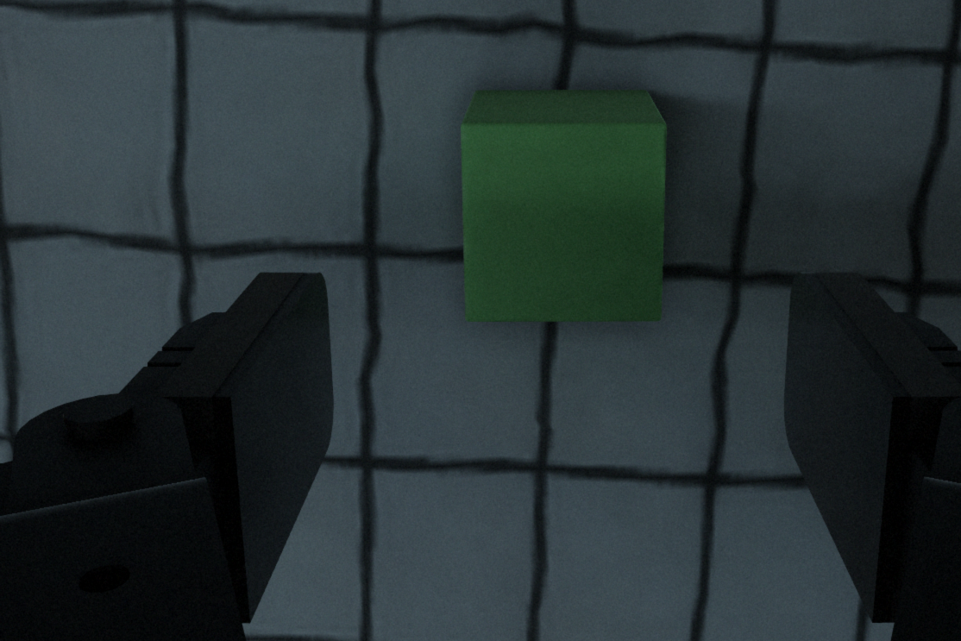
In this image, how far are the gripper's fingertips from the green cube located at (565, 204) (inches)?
2.4
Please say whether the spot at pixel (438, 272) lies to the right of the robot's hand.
No.
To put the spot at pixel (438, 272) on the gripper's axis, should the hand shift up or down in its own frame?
down
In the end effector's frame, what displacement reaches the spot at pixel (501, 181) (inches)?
left by 0.4, up by 0.3 and forward by 2.4
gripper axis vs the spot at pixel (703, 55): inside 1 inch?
No.
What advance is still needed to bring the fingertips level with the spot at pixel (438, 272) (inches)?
3.9
